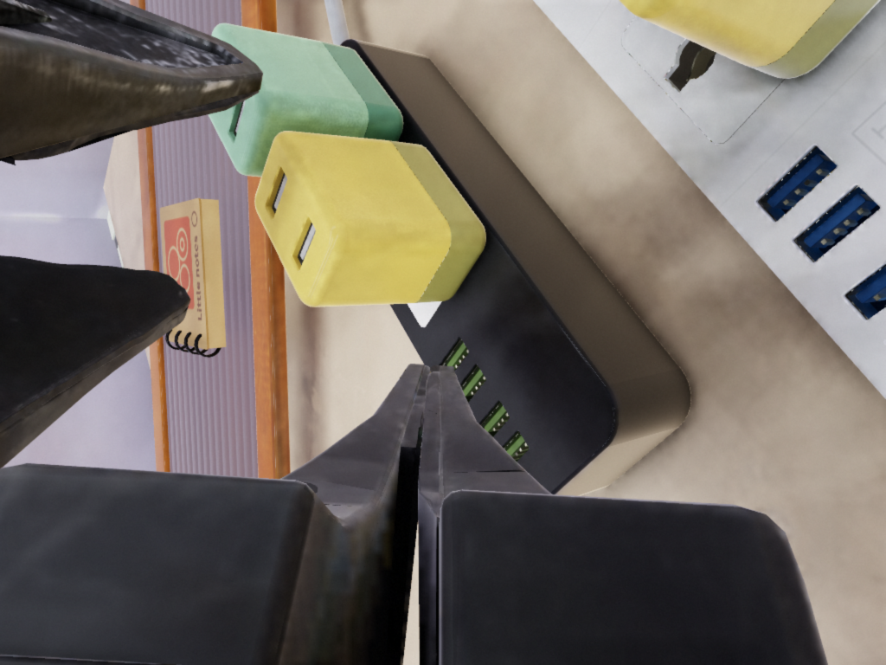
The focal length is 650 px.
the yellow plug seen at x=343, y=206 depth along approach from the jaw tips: 2.4 cm
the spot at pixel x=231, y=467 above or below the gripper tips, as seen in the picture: below
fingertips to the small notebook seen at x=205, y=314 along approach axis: 11.3 cm
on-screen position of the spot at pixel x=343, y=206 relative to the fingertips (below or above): above
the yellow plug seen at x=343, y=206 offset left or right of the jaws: 2.1 cm left
